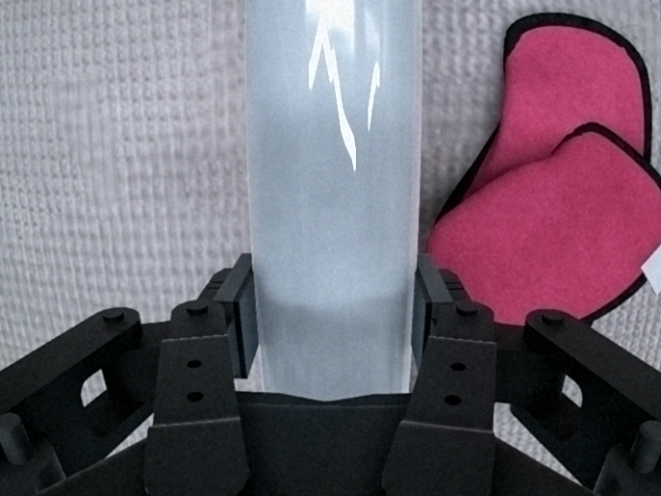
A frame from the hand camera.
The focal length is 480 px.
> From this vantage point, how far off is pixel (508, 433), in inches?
Around 11.5 inches
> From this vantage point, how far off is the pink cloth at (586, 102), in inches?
Around 8.3 inches
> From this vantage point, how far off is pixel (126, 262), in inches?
Around 10.4 inches
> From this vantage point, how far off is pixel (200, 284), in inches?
Around 10.5 inches
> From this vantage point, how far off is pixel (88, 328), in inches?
Around 3.6 inches
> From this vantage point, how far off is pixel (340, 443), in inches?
Around 2.6 inches
